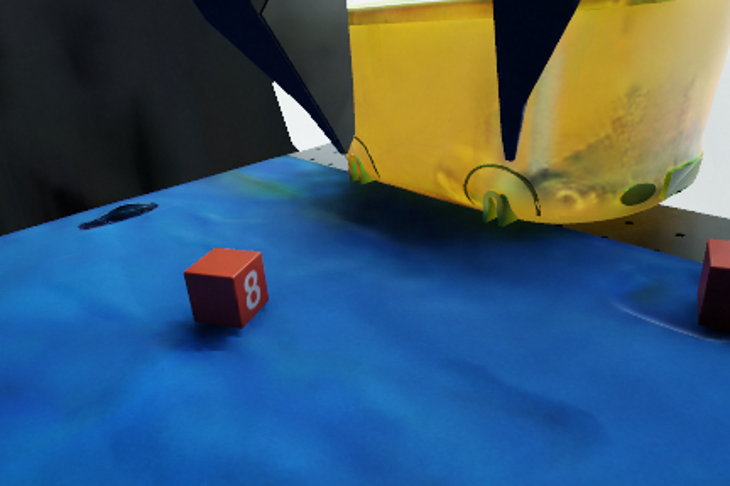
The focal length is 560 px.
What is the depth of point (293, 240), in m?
0.379
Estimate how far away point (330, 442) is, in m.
0.205
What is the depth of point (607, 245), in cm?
32.2
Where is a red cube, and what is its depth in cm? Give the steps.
Pixel: (215, 299)
Edges: (185, 288), (266, 288)
Size in the image = 266 − 185 = 81 px
True size ≈ 4.2 cm
Depth = focal length × true size / size in the image = 560 × 4.2 / 81 = 29.0 cm
